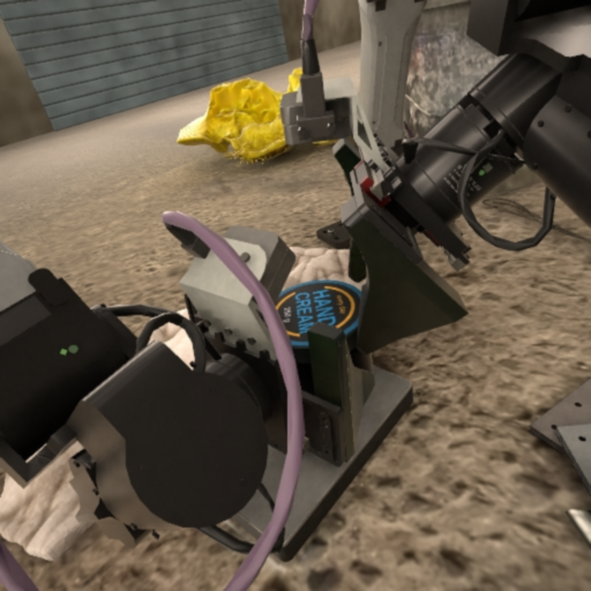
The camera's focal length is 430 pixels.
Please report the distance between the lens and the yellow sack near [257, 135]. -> 1.116 m.
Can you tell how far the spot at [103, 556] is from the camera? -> 0.311 m.
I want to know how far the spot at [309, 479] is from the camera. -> 0.309 m.
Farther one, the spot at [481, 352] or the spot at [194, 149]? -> The spot at [194, 149].
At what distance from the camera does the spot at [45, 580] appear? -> 0.305 m.
